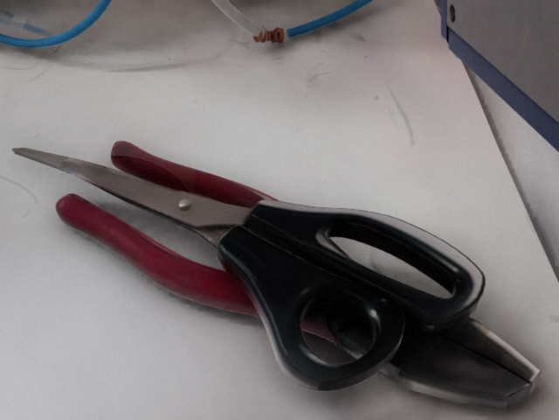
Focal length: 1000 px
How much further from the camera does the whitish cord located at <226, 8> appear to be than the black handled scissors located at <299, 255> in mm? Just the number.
90
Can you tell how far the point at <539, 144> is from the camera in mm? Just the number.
418
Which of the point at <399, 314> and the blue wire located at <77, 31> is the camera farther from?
blue wire located at <77, 31>
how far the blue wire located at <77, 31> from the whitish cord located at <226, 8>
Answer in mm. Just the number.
78
